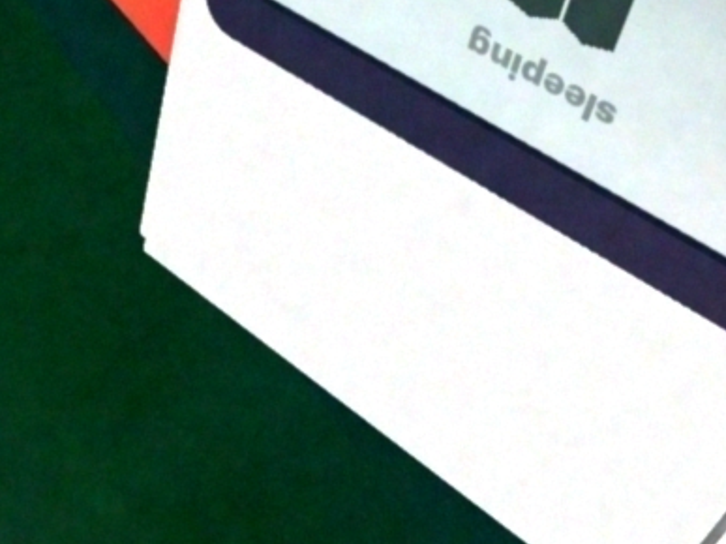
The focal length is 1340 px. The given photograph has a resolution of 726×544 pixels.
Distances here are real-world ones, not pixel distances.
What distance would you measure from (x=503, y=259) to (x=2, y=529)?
0.998 feet

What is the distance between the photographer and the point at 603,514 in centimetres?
22.5

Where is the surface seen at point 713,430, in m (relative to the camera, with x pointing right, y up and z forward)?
(0.052, -0.024, 0.203)

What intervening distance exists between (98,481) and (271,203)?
19.2 centimetres

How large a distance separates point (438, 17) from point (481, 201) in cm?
3.3

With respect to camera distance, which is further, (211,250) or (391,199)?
(211,250)

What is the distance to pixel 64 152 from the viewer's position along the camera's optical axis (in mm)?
333

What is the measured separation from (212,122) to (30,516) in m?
0.248

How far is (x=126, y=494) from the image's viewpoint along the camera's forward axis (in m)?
0.395

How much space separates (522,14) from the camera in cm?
17.9

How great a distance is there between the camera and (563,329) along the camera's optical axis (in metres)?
0.211

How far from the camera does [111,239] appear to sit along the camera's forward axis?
1.110 ft

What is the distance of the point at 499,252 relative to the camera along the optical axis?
21.1 centimetres

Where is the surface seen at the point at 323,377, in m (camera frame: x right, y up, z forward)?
(-0.007, -0.020, 0.253)

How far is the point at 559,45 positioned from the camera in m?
0.178

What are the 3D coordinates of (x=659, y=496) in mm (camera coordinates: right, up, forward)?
(47, -36, 216)

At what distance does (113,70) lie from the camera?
0.306 metres

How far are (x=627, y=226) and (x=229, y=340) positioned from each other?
0.531 ft

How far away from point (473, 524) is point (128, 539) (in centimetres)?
14.3
